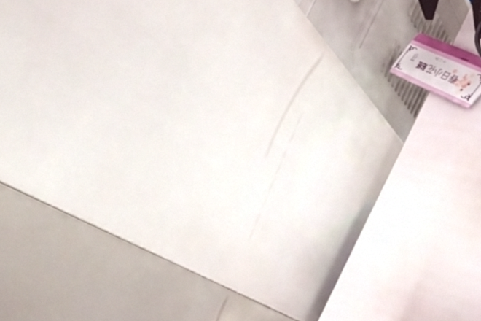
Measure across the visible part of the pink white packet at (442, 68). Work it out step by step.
Real size: about 6.6 cm
Opposite edges: (432, 91), (453, 46)
Size in the image = sqrt((453 - 432)^2 + (91 - 46)^2) = 50 px
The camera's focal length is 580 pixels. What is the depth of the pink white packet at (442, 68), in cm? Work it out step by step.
Distance from the camera = focal length * real size / size in the image = 580 * 6.6 / 50 = 76.6 cm
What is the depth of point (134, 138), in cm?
48.7
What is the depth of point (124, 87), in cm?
46.6
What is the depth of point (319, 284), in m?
0.75
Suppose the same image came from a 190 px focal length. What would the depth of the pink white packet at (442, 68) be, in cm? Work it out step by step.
Distance from the camera = focal length * real size / size in the image = 190 * 6.6 / 50 = 25.1 cm
